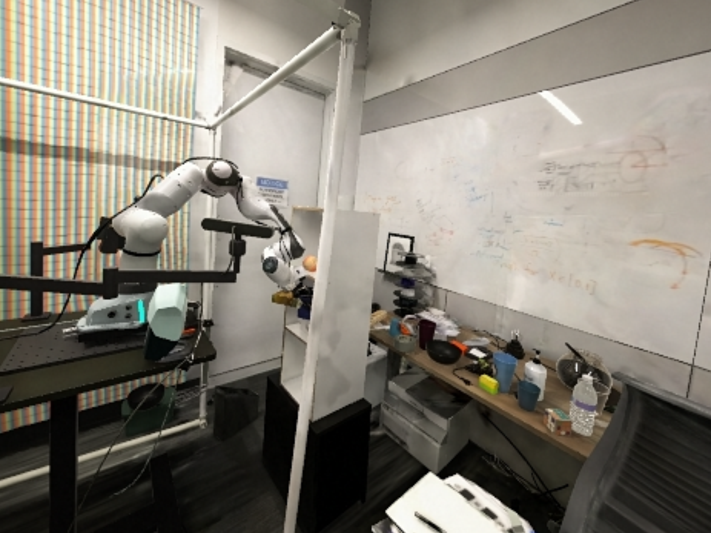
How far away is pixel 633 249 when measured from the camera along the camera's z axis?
1.254 meters

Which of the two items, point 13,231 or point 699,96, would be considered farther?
point 13,231

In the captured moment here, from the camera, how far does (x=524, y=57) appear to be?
4.761 feet

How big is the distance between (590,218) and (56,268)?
269.3cm

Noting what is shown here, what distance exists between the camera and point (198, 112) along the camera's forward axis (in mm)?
1734

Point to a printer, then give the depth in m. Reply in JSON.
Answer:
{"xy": [433, 403], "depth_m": 1.810}

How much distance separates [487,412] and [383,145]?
206.3 cm

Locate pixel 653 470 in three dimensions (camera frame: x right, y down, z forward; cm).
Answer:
(74.1, 48.7, 79.4)

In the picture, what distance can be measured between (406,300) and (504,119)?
1.266 metres

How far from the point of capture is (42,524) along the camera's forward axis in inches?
52.20

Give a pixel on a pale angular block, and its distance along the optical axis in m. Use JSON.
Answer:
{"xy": [158, 317], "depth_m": 0.873}

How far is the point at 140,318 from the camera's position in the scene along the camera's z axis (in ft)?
3.274

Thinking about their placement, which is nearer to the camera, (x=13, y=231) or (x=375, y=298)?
(x=13, y=231)

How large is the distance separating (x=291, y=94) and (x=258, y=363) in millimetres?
2315

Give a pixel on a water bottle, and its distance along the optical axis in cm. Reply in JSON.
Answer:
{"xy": [585, 424], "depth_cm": 103.3}

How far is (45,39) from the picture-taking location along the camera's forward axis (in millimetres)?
1206

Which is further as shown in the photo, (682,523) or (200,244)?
(200,244)

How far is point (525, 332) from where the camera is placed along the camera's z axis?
1.643 m

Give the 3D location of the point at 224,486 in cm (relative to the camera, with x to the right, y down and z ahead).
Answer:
(-63.9, 104.0, 155.5)

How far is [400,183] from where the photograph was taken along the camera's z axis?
2233 mm
